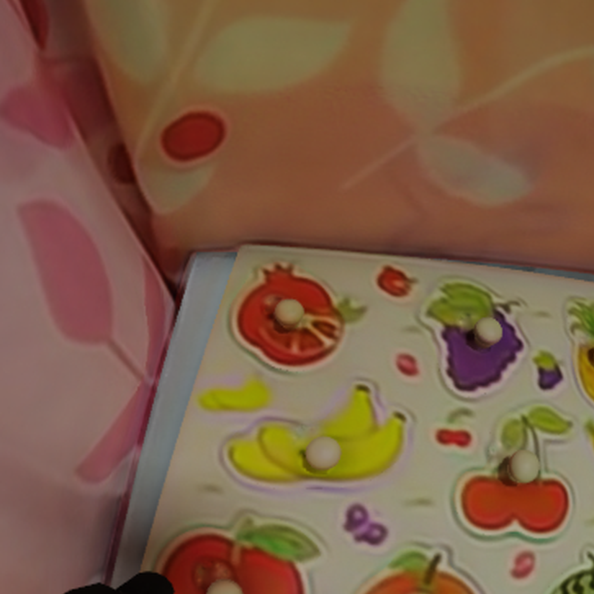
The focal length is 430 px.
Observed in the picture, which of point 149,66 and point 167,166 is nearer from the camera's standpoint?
point 149,66

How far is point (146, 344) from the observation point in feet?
0.568

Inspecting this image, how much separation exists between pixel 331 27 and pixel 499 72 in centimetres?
6.7

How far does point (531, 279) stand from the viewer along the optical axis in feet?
0.710

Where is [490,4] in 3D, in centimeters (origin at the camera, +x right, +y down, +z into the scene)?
(7.0, -10.6, 11.8)

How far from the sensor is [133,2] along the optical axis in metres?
0.128

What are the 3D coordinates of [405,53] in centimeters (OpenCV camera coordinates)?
(4.2, -9.5, 14.4)

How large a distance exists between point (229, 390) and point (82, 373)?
0.242 feet

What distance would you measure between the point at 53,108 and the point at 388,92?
13.0 cm

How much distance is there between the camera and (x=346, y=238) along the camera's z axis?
239 millimetres

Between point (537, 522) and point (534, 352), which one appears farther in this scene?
point (534, 352)

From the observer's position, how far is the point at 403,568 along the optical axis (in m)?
0.136

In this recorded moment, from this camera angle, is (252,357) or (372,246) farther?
(372,246)

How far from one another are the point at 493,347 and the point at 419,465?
71 mm

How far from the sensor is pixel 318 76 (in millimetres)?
157

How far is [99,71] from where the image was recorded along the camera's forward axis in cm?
14.3

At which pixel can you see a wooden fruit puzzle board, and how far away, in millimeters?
(427, 513), 149 millimeters

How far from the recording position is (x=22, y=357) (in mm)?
110
